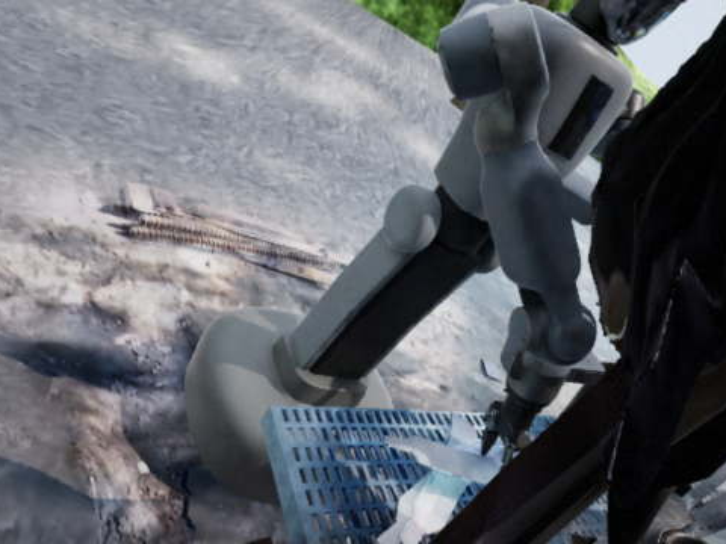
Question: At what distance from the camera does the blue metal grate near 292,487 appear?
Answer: 31.3 in.

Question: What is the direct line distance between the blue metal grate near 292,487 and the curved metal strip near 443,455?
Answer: 9.7 in.

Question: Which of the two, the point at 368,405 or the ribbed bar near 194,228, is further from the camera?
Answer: The ribbed bar near 194,228.

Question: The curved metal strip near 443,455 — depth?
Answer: 35.6 in.

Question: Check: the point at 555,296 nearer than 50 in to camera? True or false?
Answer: True.

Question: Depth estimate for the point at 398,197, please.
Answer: 48.2 in.

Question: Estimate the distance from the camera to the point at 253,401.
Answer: 55.6 in.

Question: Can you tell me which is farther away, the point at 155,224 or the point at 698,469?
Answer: The point at 155,224.

